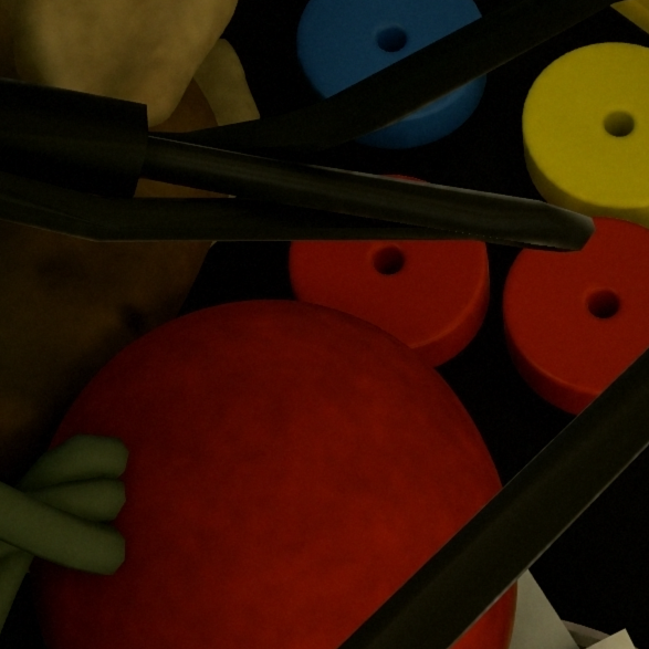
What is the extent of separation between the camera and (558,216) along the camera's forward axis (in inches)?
12.14

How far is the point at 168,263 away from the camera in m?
0.453

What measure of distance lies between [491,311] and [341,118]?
204 millimetres

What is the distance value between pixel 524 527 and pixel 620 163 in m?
0.320

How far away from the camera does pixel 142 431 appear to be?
40.0cm

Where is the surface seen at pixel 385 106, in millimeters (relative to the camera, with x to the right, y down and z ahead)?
(6, -23, 286)

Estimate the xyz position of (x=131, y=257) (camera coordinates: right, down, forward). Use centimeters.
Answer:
(-3.2, -1.1, 44.6)

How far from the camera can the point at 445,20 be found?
50.8 cm

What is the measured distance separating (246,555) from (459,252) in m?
0.111

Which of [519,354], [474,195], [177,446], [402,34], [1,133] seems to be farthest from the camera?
[402,34]

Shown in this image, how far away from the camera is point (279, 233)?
296 mm

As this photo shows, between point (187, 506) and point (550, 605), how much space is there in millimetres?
84

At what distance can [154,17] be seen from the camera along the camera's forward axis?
44.8cm

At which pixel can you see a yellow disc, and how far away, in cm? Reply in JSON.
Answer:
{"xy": [632, 139], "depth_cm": 49.6}

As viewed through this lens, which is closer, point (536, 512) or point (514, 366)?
point (536, 512)

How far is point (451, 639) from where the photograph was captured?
17.3 cm

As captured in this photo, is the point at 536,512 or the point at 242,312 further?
the point at 242,312

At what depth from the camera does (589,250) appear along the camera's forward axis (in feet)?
1.588
